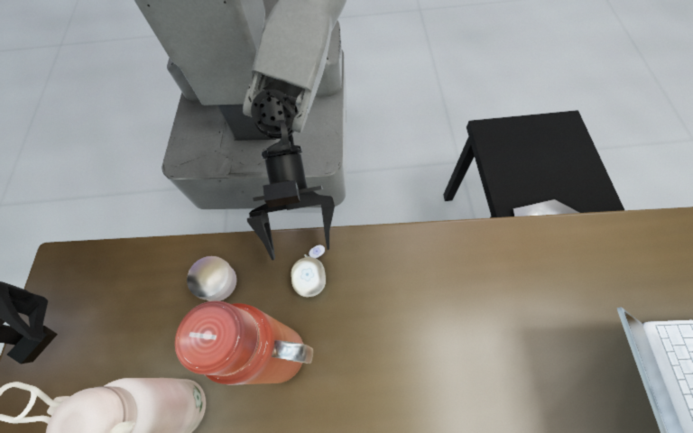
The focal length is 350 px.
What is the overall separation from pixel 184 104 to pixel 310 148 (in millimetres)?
428

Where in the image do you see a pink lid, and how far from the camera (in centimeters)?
(91, 410), 33.3 centimeters

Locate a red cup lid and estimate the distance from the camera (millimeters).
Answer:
(230, 336), 299 millimeters

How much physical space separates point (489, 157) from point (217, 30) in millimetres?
617

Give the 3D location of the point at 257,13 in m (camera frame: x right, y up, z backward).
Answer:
(-0.182, 0.416, -0.710)

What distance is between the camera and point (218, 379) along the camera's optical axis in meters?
0.34

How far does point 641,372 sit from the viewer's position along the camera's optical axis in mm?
360

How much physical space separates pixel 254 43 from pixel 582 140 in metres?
0.74

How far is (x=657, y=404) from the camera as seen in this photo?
347 mm

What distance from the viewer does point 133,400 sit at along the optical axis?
0.38 m

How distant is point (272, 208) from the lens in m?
0.56

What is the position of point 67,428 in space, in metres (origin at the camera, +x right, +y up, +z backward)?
(-0.263, -0.199, -0.327)

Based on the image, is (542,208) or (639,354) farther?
(542,208)

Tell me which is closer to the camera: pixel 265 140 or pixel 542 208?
pixel 542 208

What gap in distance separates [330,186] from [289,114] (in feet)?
1.54

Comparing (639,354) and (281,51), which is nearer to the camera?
(639,354)

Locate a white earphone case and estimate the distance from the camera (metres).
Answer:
(303, 277), 0.569 metres

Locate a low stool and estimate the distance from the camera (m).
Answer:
[569,170], 0.757 m

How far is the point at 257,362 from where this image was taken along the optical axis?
346 millimetres

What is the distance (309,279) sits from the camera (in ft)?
1.86

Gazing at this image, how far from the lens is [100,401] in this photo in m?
0.34
